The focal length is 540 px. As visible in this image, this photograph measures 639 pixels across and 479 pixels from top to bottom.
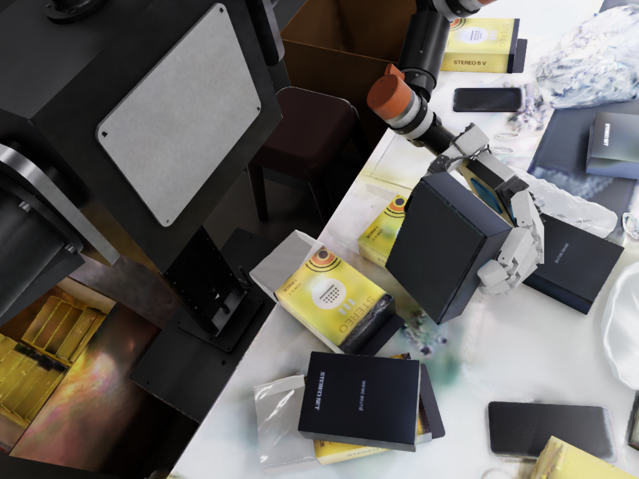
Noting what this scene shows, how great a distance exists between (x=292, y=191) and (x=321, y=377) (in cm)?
137.5

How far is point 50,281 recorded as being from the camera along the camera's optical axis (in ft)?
2.04

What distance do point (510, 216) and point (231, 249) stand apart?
3.114ft

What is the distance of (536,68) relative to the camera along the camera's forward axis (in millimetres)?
1251

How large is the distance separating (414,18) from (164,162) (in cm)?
57.9

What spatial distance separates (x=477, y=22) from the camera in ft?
4.24

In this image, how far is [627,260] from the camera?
950 millimetres

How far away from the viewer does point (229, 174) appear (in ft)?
2.48

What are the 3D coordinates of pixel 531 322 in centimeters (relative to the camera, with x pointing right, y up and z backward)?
(36.5, -14.2, -92.2)

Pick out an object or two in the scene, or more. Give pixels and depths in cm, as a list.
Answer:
- yellow cardboard box [350,295]: 95.1 cm
- black phone [470,99]: 122.6 cm

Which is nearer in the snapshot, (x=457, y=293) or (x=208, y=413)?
(x=457, y=293)

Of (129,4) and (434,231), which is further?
(434,231)

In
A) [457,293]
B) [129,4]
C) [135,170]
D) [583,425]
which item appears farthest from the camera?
[583,425]

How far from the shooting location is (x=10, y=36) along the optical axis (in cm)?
56.4

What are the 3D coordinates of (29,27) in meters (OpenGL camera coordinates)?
(-0.307, 0.225, -0.568)

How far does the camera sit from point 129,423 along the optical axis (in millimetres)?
1540

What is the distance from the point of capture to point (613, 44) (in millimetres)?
1193

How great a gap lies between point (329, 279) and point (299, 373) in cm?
17.5
